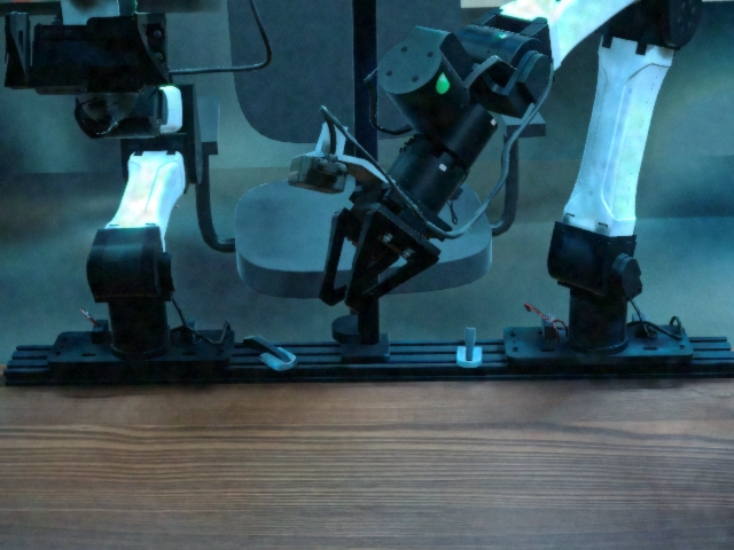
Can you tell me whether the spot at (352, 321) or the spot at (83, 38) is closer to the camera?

spot at (83, 38)

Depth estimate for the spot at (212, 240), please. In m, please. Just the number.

2.51

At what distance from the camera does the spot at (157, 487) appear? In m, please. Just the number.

1.26

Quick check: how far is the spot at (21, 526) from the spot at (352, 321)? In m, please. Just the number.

0.44

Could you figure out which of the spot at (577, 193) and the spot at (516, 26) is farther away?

spot at (577, 193)

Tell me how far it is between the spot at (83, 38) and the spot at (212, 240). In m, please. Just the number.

1.32

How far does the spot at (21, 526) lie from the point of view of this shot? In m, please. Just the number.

1.21

